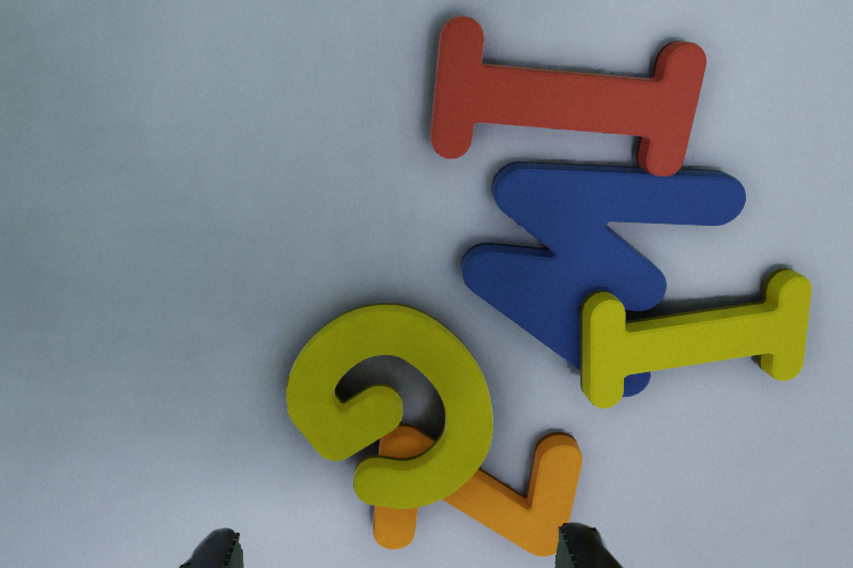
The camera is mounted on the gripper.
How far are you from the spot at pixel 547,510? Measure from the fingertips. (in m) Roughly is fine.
0.05 m
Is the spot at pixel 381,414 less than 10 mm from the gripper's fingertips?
No
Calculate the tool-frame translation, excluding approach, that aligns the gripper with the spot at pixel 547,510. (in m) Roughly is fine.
Right: 0.03 m / down: 0.03 m
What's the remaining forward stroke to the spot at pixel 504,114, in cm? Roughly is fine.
4 cm
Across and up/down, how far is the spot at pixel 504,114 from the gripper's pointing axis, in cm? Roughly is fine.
Right: 2 cm / up: 6 cm
